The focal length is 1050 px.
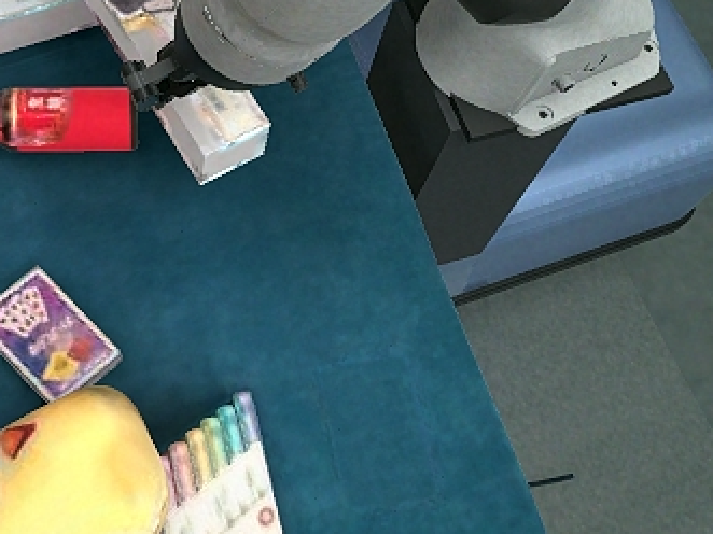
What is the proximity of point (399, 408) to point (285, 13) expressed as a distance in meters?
0.387

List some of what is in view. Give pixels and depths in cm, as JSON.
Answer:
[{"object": "red bottle", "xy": [63, 125], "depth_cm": 79.1}, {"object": "yellow plush toy", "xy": [89, 496], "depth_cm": 64.2}, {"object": "purple card pack", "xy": [50, 317], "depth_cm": 75.5}]

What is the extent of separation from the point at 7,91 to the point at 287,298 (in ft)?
0.875

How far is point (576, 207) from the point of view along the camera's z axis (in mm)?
1340

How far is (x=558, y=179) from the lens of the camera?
1322 millimetres

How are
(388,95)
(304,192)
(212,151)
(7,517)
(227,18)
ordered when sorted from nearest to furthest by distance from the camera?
(227,18) → (7,517) → (212,151) → (304,192) → (388,95)

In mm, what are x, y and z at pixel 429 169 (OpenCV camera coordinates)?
(67, -90, 972)

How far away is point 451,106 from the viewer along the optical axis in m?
0.918

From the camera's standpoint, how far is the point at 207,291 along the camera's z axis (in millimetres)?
805

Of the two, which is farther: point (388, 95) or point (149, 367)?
point (388, 95)

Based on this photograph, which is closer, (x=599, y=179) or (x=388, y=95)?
(x=388, y=95)

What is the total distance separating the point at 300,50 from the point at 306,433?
32.9 cm

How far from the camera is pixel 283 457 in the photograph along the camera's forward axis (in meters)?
0.764

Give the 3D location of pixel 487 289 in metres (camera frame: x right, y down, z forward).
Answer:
(0.183, 0.032, 1.478)

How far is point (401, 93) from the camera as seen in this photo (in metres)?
0.988

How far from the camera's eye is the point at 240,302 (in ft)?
2.646

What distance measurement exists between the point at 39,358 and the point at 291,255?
0.211m

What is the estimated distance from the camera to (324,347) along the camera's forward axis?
2.640 ft
